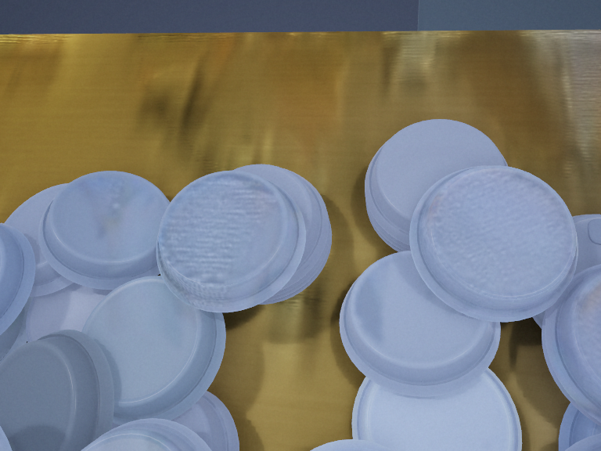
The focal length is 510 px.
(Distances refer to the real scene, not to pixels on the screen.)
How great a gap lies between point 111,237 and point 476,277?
0.669ft

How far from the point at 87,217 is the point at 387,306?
0.599ft

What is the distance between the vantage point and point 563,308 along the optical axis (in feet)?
0.81

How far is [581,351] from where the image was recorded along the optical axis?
229mm

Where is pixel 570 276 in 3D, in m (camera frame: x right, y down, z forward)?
(0.133, 0.025, 0.251)

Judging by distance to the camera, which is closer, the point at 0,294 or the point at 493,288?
the point at 493,288

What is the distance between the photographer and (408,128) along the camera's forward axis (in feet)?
0.99

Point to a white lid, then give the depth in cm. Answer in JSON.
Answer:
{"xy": [384, 349], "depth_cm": 25.2}

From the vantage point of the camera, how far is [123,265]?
0.967 feet

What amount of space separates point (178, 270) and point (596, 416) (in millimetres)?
208

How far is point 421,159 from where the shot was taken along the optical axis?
0.958 feet

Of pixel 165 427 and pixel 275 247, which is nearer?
pixel 165 427

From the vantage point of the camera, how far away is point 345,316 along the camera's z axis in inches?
11.01

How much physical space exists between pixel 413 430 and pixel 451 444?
1.9 centimetres

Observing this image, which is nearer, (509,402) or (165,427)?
(165,427)

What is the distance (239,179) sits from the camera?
283 millimetres

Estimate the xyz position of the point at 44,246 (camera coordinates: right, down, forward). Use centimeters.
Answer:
(-14.9, 1.2, 29.9)

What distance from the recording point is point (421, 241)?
262mm
